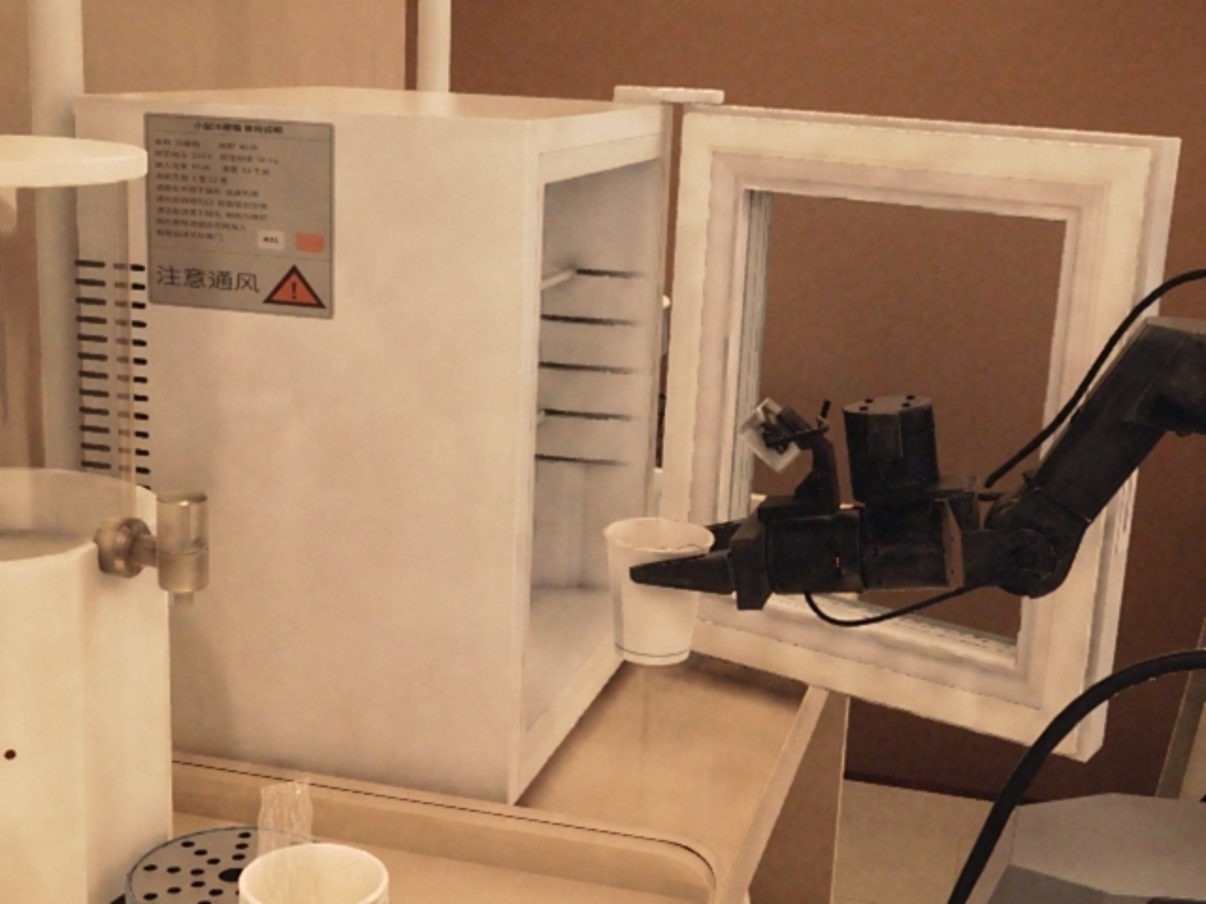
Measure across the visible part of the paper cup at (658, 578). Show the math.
Physical size ≈ 10.6 cm
Edges: (658, 518), (658, 664)
Size in the image = 664 − 518 = 146 px
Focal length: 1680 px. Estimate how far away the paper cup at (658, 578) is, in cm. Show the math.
Depth = focal length × physical size / size in the image = 1680 × 10.6 / 146 = 122.0 cm
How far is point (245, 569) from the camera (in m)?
1.110
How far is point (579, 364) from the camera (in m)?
1.369
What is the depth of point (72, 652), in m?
0.877
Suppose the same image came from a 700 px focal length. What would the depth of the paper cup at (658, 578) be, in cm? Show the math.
Depth = focal length × physical size / size in the image = 700 × 10.6 / 146 = 50.8 cm
